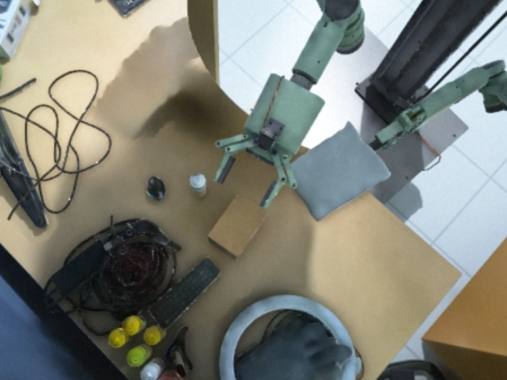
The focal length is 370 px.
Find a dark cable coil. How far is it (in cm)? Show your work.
Pixel: (123, 255)
Opposite edges: (107, 284), (164, 256)
Apparent size = sqrt((164 - 107)^2 + (284 - 256)^2) = 64 px
Actual size: about 11.8 cm
Depth = focal length * actual size / apparent size = 370 * 11.8 / 64 = 68.2 cm
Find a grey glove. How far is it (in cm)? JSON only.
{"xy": [289, 366], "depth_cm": 67.0}
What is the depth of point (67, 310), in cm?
70.6
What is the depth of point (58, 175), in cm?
74.2
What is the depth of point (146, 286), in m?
0.683
